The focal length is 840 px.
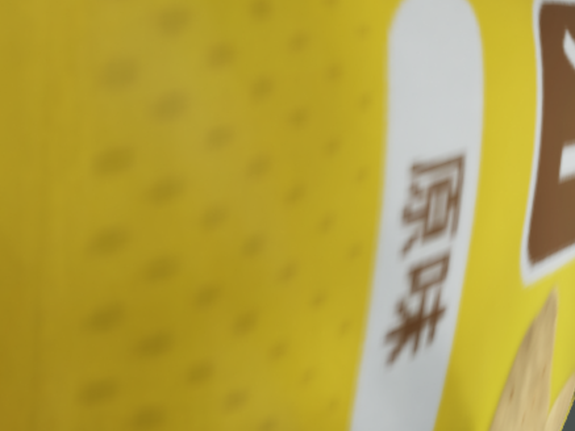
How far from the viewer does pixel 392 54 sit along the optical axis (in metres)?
0.08

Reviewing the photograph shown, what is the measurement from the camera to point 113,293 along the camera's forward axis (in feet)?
0.23

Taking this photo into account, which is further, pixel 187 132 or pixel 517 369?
pixel 517 369

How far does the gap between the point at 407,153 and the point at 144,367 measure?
33mm

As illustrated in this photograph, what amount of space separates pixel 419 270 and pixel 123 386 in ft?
0.11

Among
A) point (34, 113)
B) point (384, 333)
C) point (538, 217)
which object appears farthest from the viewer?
point (538, 217)

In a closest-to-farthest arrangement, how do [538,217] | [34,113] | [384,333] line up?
[34,113] → [384,333] → [538,217]

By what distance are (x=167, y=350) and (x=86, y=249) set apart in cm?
1.3

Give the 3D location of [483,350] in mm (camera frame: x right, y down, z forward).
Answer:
(24, 17, 106)

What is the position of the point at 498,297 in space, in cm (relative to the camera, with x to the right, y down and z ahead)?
(2.6, 1.0, 10.5)

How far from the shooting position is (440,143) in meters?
0.09

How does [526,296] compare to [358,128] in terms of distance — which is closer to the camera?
[358,128]

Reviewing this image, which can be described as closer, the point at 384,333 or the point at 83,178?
the point at 83,178

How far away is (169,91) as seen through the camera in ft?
0.21

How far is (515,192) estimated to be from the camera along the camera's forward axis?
10.2cm

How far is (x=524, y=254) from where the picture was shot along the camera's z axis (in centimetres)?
10.9

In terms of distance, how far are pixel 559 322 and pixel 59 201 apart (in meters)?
0.09

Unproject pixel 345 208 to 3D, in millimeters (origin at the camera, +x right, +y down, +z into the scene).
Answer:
(5, -1, 80)

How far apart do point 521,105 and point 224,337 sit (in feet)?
0.15

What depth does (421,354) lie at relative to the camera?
0.09m

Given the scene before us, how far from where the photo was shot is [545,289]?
0.394 ft

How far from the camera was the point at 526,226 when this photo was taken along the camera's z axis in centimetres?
10.8
